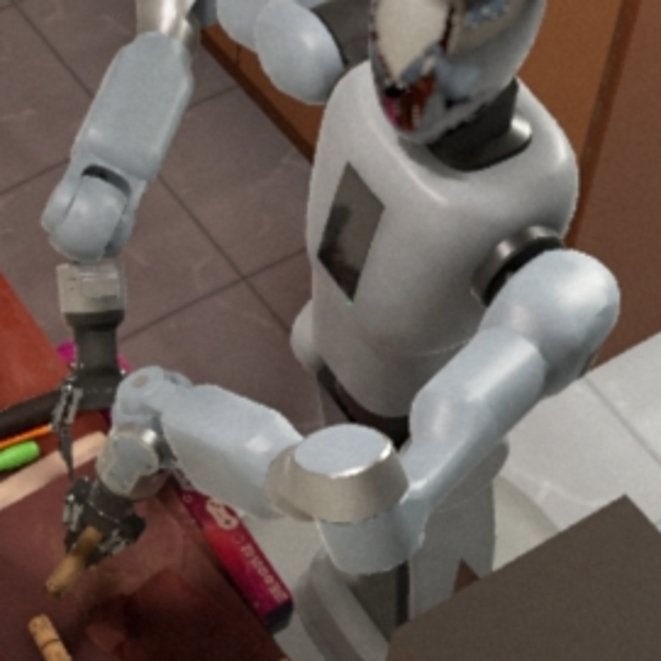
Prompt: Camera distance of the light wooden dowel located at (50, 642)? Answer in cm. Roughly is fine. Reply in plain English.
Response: In camera coordinates, the light wooden dowel located at (50, 642) has a depth of 284 cm.

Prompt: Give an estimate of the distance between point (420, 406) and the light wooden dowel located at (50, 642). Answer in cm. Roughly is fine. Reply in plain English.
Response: From point (420, 406) to the light wooden dowel located at (50, 642) it is 65 cm.

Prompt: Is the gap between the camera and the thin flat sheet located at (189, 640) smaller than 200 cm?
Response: No.

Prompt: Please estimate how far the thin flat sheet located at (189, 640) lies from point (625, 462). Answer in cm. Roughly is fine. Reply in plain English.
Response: Point (625, 462) lies at a distance from the thin flat sheet located at (189, 640) of about 125 cm.

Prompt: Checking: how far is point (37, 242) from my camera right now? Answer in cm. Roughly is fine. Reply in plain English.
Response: The camera's distance to point (37, 242) comes out to 411 cm.

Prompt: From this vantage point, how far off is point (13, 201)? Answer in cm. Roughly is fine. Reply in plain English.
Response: The z-distance from the camera to point (13, 201) is 416 cm.

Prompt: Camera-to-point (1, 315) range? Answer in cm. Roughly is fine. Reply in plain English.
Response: Point (1, 315) appears at a camera distance of 315 cm.

